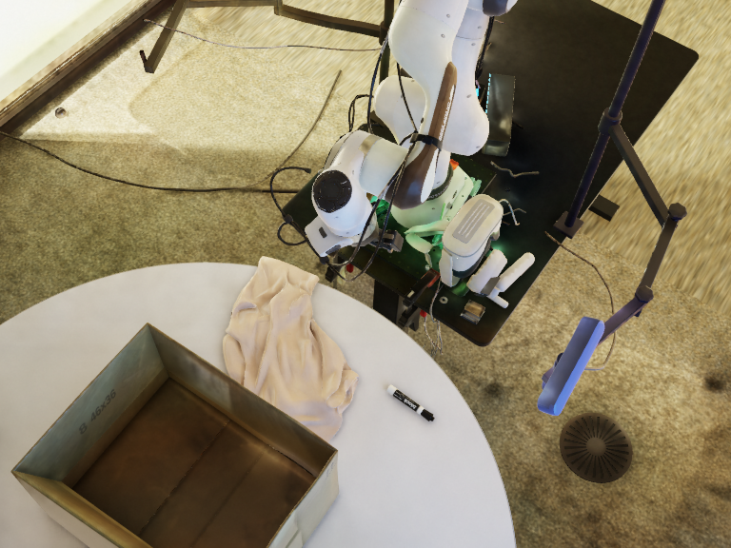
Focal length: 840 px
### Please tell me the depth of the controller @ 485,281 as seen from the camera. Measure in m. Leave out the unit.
1.93

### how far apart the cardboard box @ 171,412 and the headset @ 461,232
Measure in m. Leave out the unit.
0.74

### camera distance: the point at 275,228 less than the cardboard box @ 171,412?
Nope.

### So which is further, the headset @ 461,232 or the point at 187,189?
point at 187,189

